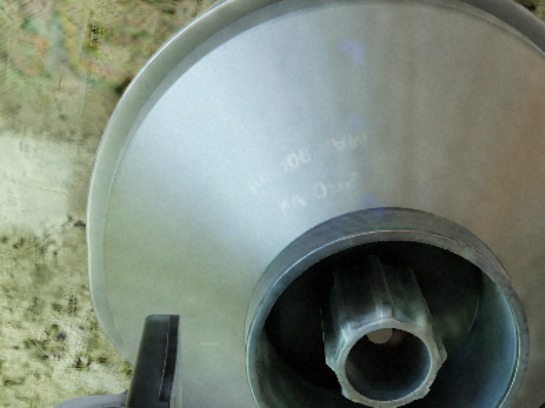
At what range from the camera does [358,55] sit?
0.19 meters

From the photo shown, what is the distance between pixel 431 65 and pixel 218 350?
2.96 inches

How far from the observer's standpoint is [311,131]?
181 mm

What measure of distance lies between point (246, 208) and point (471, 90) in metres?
0.05

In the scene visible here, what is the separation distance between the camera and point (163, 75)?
20.8 centimetres

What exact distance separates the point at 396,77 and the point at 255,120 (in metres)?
0.03

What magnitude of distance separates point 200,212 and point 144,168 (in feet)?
0.06

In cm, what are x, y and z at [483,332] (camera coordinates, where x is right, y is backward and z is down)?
(4.6, -19.3, 2.8)

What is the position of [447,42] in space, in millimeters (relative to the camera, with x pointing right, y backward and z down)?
(37, -189, -34)

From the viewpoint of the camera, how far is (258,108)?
0.611 feet

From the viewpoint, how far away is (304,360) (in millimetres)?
202

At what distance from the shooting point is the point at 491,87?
0.19m

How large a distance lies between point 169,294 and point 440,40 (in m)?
0.08

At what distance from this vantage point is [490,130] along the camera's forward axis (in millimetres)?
184

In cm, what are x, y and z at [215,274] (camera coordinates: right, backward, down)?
(-1.2, -18.4, 1.5)

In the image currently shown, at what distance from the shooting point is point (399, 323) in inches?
6.56

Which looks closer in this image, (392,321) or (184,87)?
(392,321)

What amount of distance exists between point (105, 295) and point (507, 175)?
0.349ft

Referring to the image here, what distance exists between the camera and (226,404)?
0.20 meters
